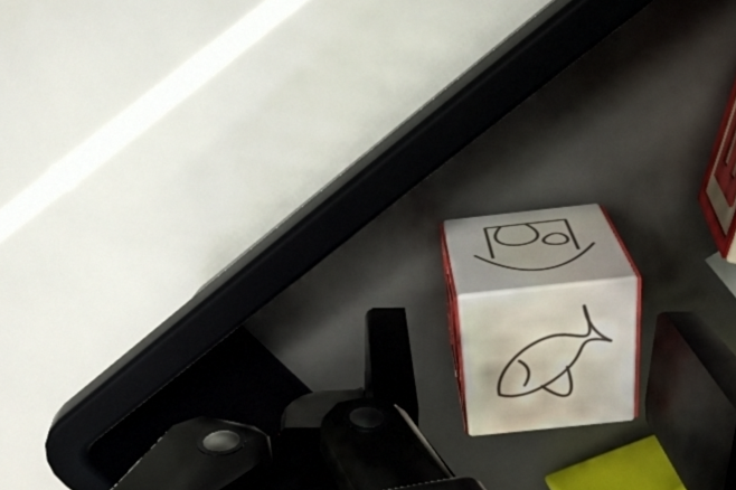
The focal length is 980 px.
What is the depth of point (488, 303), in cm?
15.8
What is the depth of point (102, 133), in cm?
17.7
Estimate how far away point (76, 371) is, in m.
0.20
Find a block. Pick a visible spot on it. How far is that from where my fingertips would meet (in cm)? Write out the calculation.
Where the fingertips would meet: pixel (523, 356), depth ≈ 17.4 cm
Block: pixel (578, 326), depth ≈ 16.1 cm
Ahead = object depth - fingertip depth = 16.1 - 17.4 = -1.3 cm
Right of the fingertips ≈ 0.7 cm
Down from the fingertips ≈ -0.6 cm
Straight-line distance = sqrt(ahead^2 + right^2 + down^2) = sqrt((-1.3)^2 + 0.7^2 + (-0.6)^2) = 1.6 cm
